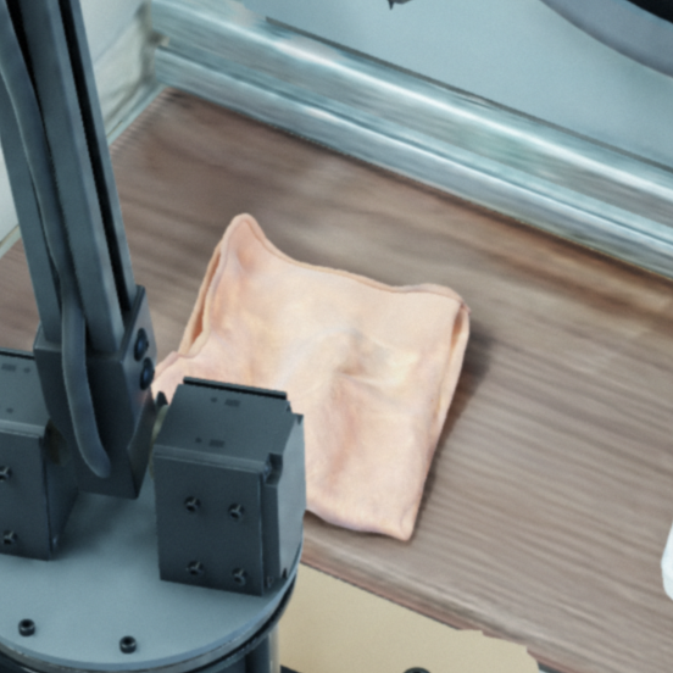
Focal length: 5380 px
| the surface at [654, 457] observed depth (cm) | 172 |
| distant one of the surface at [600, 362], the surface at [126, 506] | surface at [600, 362] |
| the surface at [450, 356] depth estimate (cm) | 174 |
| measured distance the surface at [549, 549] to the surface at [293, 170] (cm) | 20 |
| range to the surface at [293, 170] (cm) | 183 |
